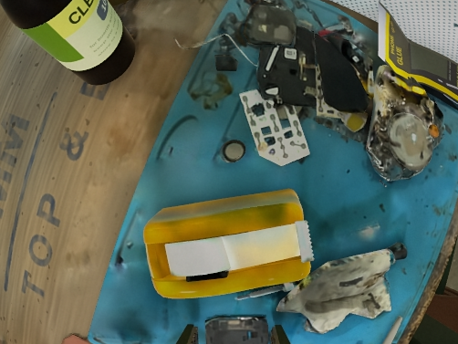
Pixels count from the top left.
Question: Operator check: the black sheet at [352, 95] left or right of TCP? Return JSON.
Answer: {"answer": "right"}

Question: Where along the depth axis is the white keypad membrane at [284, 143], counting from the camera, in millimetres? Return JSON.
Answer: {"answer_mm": 208}

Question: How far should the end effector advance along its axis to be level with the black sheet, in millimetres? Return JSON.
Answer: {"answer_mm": 8}

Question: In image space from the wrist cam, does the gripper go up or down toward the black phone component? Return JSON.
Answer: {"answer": "up"}

